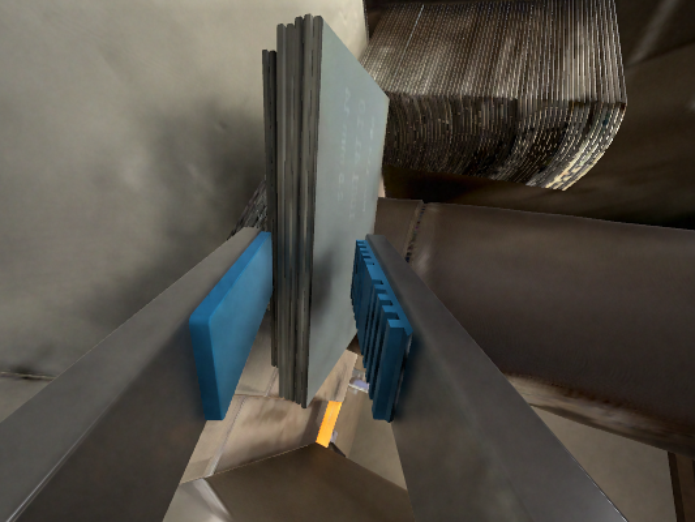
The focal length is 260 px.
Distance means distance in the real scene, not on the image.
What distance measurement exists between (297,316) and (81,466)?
6.3 cm

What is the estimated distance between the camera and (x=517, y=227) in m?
0.18

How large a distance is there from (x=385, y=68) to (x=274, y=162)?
0.514 feet

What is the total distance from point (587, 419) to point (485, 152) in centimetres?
18.2

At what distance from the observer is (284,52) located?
0.06 meters

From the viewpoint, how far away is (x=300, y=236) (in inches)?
2.86

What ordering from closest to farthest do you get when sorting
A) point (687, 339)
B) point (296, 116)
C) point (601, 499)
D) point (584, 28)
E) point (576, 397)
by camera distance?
point (601, 499) → point (296, 116) → point (687, 339) → point (576, 397) → point (584, 28)

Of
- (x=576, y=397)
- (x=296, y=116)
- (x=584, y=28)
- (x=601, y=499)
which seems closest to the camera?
(x=601, y=499)

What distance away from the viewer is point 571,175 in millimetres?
192

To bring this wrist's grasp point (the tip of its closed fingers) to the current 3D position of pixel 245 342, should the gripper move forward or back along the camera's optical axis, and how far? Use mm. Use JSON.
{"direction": "back", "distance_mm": 29}

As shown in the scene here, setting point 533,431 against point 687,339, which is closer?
point 533,431

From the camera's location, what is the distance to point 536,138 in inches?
6.95

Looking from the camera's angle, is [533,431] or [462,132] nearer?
[533,431]

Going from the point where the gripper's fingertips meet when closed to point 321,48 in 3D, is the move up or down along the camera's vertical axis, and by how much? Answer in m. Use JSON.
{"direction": "up", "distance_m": 0.050}

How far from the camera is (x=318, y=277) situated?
0.263 feet

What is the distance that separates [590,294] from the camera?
15.0 centimetres

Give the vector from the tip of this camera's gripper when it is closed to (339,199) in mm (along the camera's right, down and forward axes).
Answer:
(9, -22, 1)

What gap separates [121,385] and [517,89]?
0.713ft

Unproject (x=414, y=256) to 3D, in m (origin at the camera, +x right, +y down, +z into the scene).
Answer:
(0.043, -0.003, 0.177)

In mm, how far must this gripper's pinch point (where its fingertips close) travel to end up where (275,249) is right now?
18

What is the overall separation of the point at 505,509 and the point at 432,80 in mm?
212

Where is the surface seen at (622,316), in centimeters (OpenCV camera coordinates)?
(13.9, 2.9, 14.4)

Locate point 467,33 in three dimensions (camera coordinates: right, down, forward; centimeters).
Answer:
(8.4, -16.4, 19.3)

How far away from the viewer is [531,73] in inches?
6.56

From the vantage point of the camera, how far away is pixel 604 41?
173 mm

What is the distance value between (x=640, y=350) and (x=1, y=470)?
21.2 cm

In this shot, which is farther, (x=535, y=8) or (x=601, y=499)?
(x=535, y=8)
